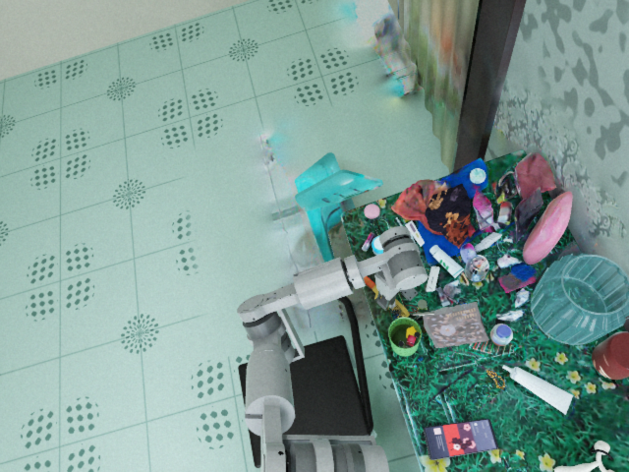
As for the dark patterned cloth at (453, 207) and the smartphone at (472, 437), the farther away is the dark patterned cloth.
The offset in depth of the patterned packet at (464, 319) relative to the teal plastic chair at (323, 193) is -0.22 m.
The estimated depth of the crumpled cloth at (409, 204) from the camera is 1.45 m.
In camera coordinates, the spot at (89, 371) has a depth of 2.20 m.
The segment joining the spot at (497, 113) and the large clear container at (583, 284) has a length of 0.64 m.
